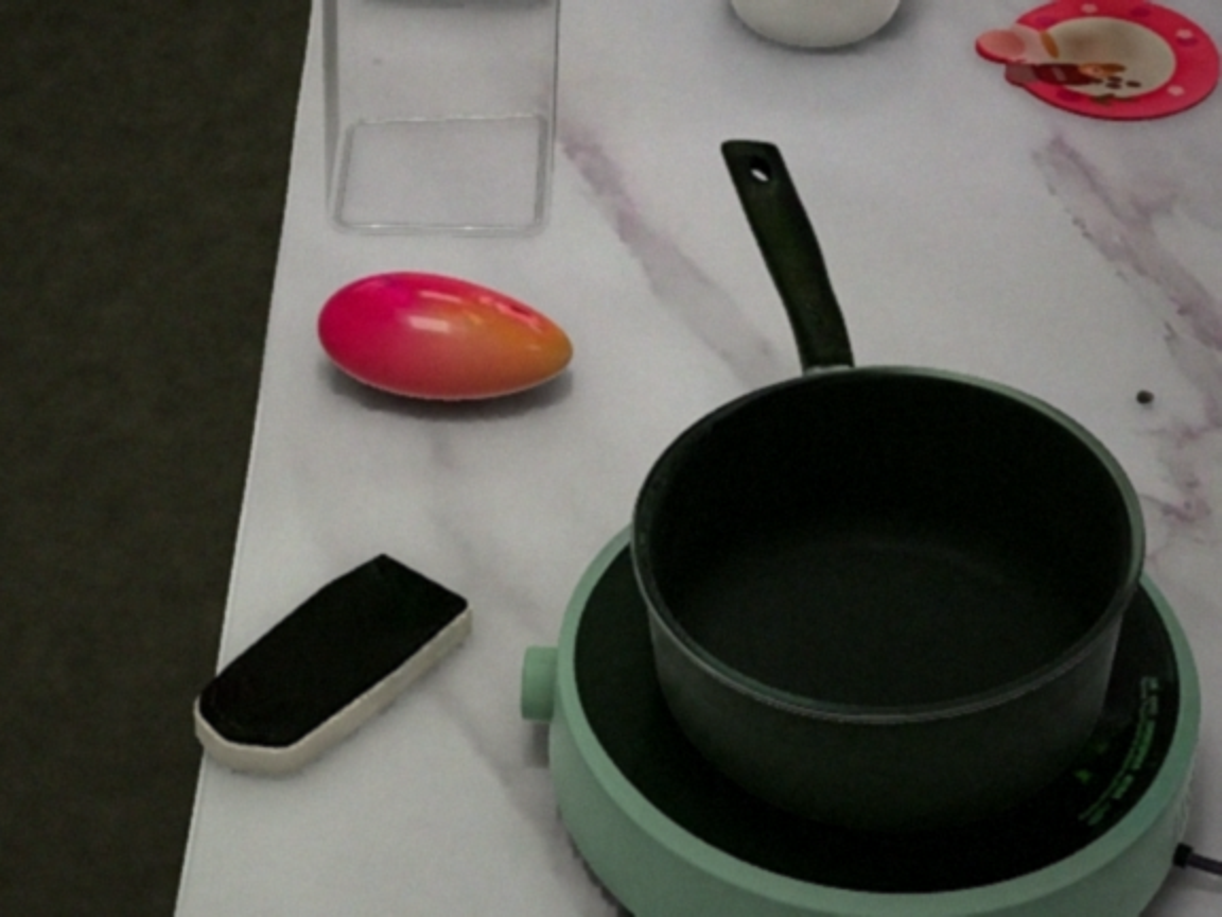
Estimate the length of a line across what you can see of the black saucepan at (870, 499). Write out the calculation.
Physical size ≈ 19.7 cm
Endpoints: (664, 450), (1143, 566)
Size in the image = sqrt((1143 - 664)^2 + (566 - 450)^2) = 493 px
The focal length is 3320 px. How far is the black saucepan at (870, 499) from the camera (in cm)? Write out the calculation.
Distance = focal length * physical size / size in the image = 3320 * 19.7 / 493 = 132.7 cm
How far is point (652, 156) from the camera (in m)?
1.748
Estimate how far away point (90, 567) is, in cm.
255.2
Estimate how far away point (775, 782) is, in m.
1.304
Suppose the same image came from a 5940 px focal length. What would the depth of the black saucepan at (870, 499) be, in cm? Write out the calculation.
Distance = focal length * physical size / size in the image = 5940 * 19.7 / 493 = 237.4 cm
